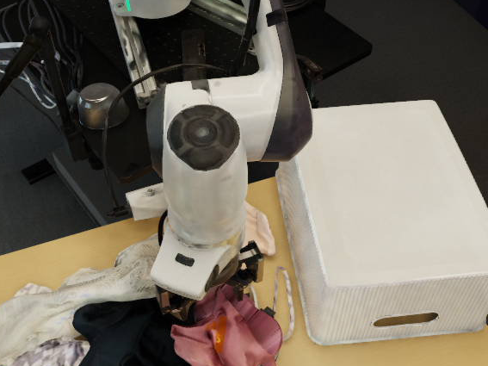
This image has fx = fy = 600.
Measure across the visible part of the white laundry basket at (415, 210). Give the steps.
True size ~ 40.3 cm
Edge pixels: (373, 104), (395, 339)
Apparent size = sqrt((395 - 373)**2 + (339 - 104)**2) = 236 px
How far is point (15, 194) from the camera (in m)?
2.124
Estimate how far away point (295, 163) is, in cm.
99.0
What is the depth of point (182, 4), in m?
1.219
